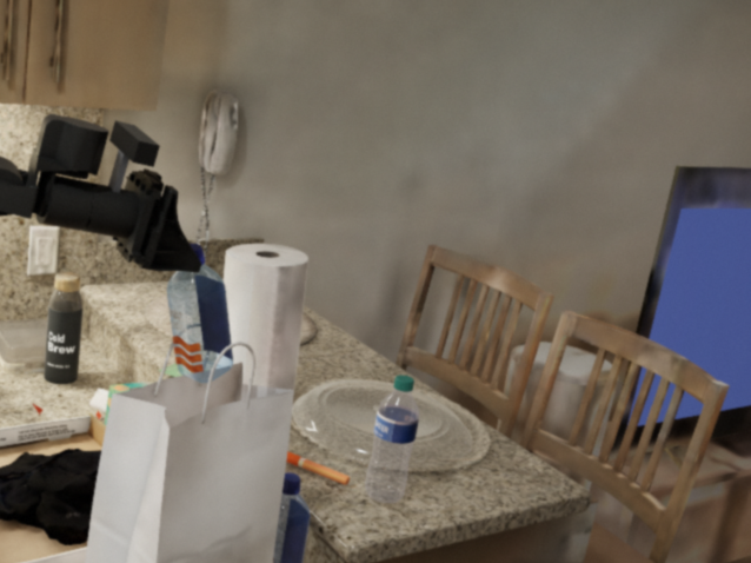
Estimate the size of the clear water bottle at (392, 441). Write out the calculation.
Actual size ≈ 18.0 cm
Opposite edges: (381, 502), (402, 392)
Size in pixels = √((402 - 381)² + (502 - 392)²) = 112 px
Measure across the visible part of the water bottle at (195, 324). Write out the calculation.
Actual size ≈ 7.3 cm
Opposite edges: (172, 327), (229, 320)
Size in pixels = √((229 - 172)² + (327 - 320)²) = 57 px
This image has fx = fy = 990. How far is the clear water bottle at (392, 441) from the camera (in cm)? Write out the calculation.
Depth = focal length · actual size / size in pixels = 990 · 18.0 / 112 = 159.1 cm
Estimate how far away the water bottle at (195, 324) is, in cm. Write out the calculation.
Depth = focal length · actual size / size in pixels = 990 · 7.3 / 57 = 126.8 cm
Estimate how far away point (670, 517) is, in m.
2.079
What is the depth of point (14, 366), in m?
2.096
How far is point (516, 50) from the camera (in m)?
2.846
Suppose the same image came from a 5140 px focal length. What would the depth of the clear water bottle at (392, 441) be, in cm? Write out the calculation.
Depth = focal length · actual size / size in pixels = 5140 · 18.0 / 112 = 826.1 cm
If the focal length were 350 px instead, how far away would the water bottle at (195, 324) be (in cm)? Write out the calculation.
Depth = focal length · actual size / size in pixels = 350 · 7.3 / 57 = 44.8 cm
